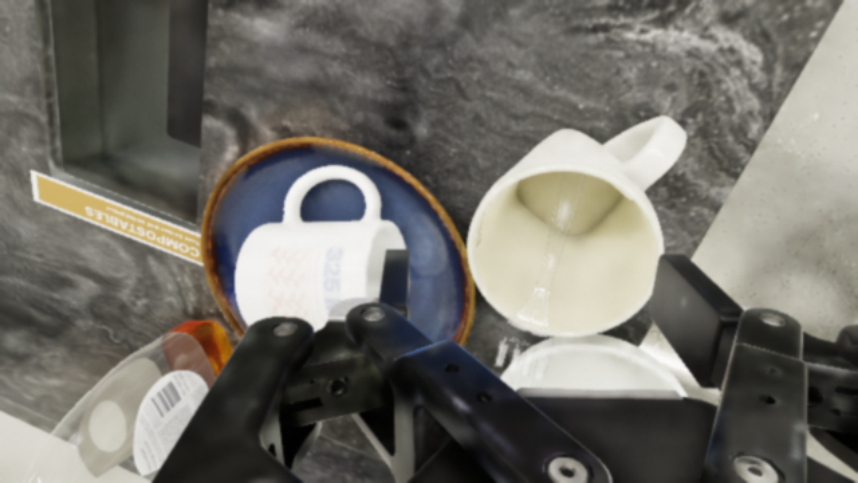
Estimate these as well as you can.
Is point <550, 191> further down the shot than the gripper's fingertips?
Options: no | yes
no
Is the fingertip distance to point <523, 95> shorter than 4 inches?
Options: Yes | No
No
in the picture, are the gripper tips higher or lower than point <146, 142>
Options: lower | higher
lower
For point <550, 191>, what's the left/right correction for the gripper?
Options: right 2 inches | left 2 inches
right 2 inches
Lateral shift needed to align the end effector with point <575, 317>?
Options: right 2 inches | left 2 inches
right 2 inches
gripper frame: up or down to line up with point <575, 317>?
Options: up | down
down
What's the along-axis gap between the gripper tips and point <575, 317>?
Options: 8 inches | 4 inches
4 inches
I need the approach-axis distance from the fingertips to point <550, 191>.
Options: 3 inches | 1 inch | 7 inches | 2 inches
7 inches
